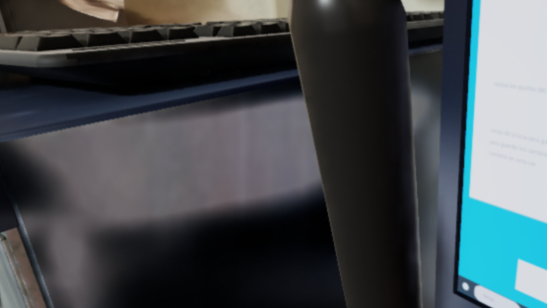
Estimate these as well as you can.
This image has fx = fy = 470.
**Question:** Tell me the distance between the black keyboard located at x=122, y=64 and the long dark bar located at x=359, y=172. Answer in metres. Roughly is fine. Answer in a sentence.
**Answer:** The vector from the black keyboard located at x=122, y=64 to the long dark bar located at x=359, y=172 has a length of 0.18 m.

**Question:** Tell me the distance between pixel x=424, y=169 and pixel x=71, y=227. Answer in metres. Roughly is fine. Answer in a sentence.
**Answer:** The vector from pixel x=424, y=169 to pixel x=71, y=227 has a length of 0.26 m.

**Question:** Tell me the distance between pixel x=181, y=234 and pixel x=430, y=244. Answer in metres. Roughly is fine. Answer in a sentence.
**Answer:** The vector from pixel x=181, y=234 to pixel x=430, y=244 has a length of 0.25 m.

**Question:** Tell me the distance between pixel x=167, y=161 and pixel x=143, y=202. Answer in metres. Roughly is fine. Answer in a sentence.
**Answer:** The vector from pixel x=167, y=161 to pixel x=143, y=202 has a length of 0.02 m.

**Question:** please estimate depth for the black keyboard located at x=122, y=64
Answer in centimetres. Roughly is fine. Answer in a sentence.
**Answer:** Along the camera's viewing axis, the black keyboard located at x=122, y=64 is 21 cm out.

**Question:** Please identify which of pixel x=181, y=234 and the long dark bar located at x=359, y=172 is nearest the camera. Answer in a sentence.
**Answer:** Weighing pixel x=181, y=234 against the long dark bar located at x=359, y=172 for camera distance, the nearer is the long dark bar located at x=359, y=172.

